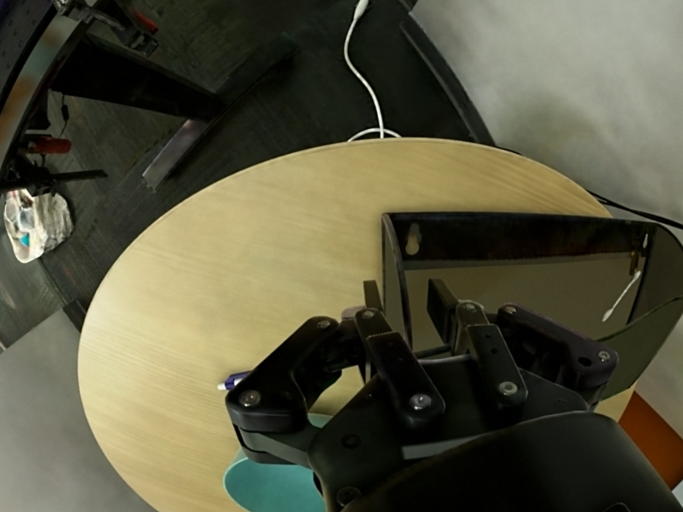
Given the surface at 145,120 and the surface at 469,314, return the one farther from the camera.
The surface at 145,120
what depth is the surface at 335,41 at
0.79 m
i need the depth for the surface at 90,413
0.29 m
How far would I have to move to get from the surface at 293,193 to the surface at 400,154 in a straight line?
0.08 m
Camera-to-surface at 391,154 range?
0.21 m
